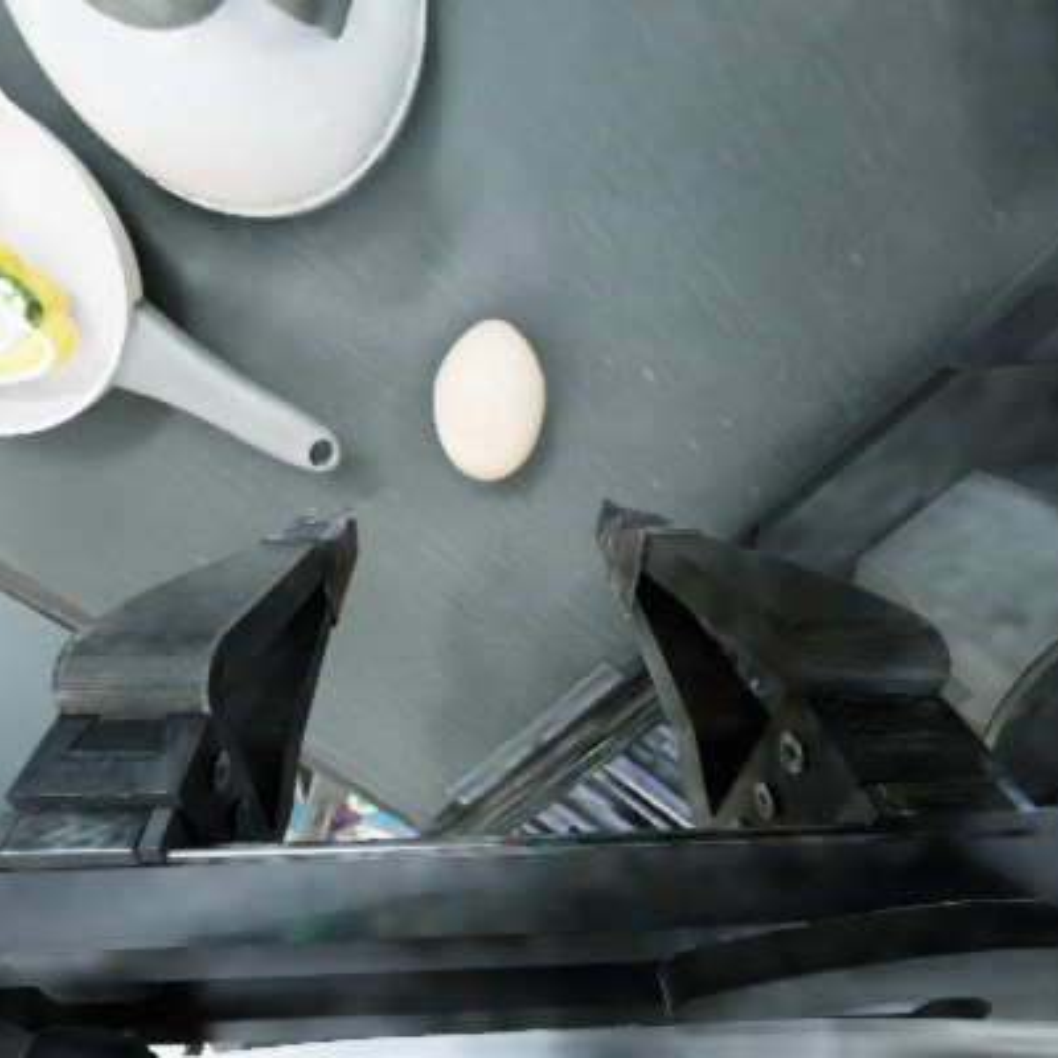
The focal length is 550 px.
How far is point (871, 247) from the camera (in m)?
0.22
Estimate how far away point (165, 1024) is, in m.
0.07
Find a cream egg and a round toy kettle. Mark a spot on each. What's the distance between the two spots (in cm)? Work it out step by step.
Cream egg: at (477, 374), depth ≈ 19.8 cm
Round toy kettle: at (276, 96), depth ≈ 15.1 cm
Gap in the image plane ≈ 8.5 cm
Depth gap = 19.8 − 15.1 = 4.7 cm
Total distance = √(gap in the image plane² + depth gap²) = √(8.5² + 4.7²) = 9.7 cm
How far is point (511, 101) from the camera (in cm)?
19.9
